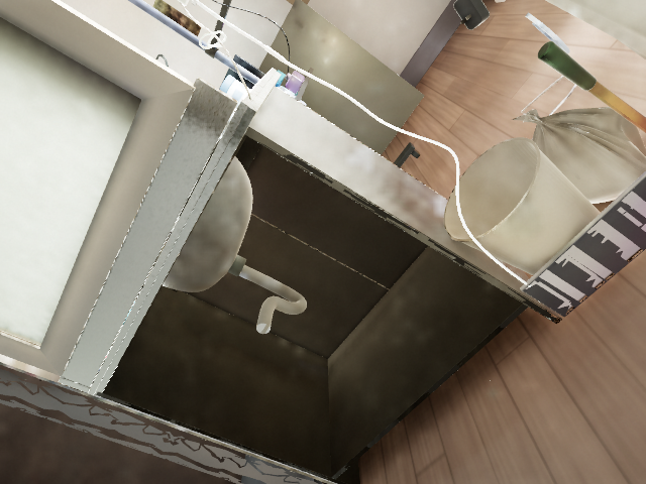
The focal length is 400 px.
Query: Given the plunger seen at (550, 49) and the spot at (360, 394), return the one closer to the camera. Tell me briefly.
Result: The plunger seen at (550, 49) is nearer the lens.
Query: Has the long white cord seen at (359, 105) got more than 60 cm of space between it and the camera?
Result: yes
Query: Find the distance between the plunger seen at (550, 49) and the long white cord seen at (359, 105). Tell me briefly.
Result: Approximately 35.4 cm.
